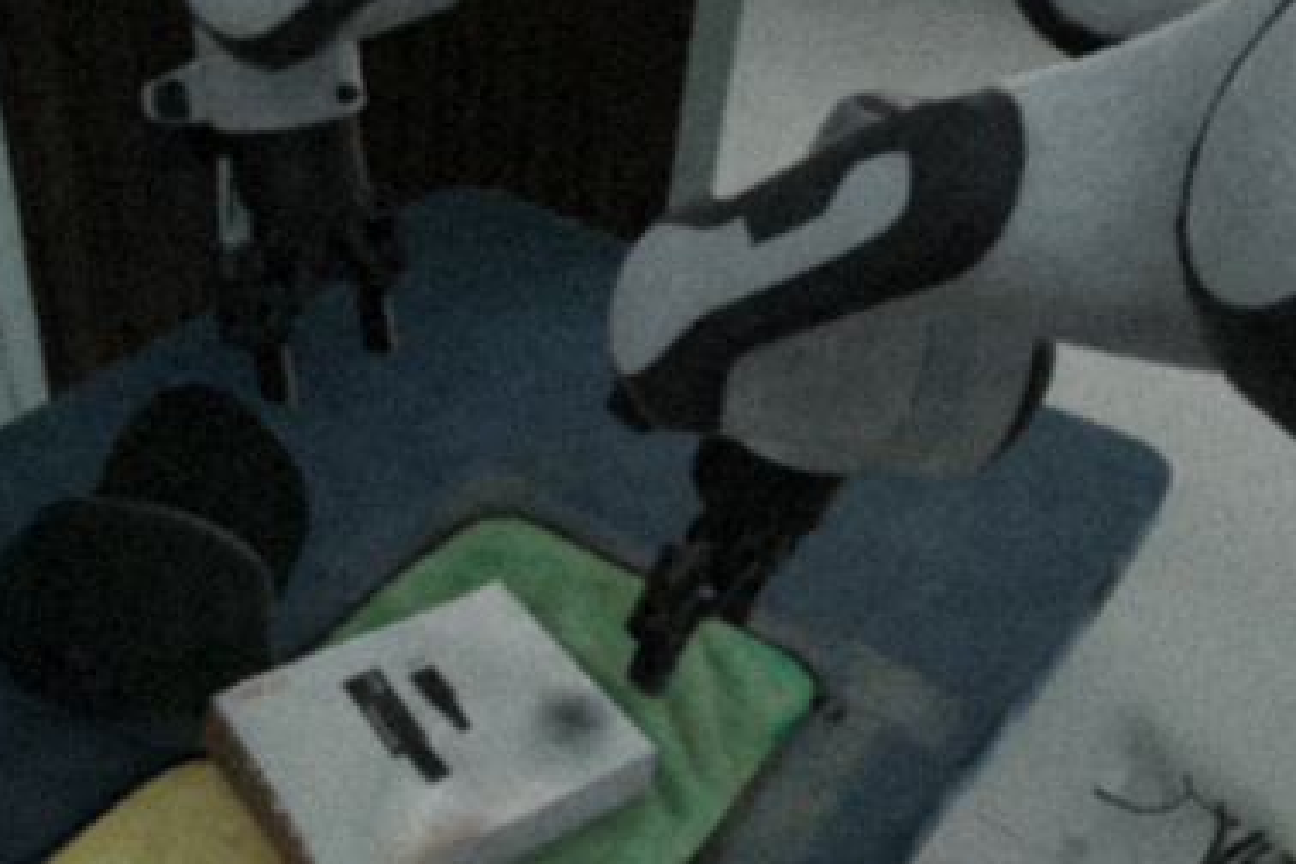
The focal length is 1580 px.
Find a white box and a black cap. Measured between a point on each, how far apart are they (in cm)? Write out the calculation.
White box: pixel (457, 790), depth ≈ 86.6 cm
Black cap: pixel (73, 577), depth ≈ 92.6 cm
Difference in the image plane ≈ 25.1 cm
Depth difference = 92.6 − 86.6 = 6.0 cm
Total distance = √(difference in the image plane² + depth difference²) = √(25.1² + 6.0²) = 25.8 cm
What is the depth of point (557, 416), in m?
1.226
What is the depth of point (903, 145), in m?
0.495
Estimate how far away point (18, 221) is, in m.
1.276
